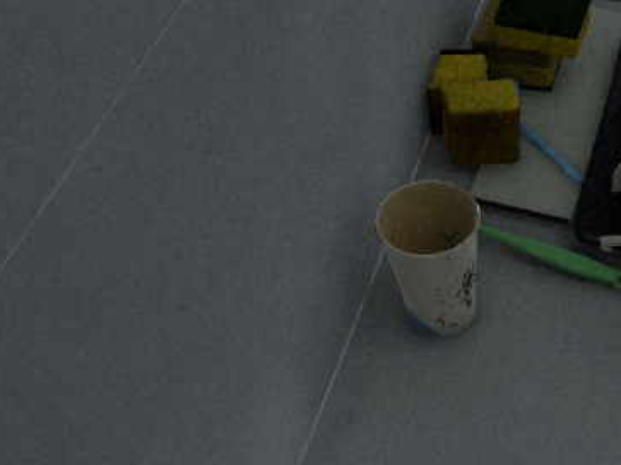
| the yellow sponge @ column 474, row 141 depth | 100.2 centimeters |
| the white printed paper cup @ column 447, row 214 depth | 87.8 centimeters |
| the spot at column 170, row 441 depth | 62.5 centimeters |
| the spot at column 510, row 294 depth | 92.0 centimeters |
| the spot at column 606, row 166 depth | 99.0 centimeters |
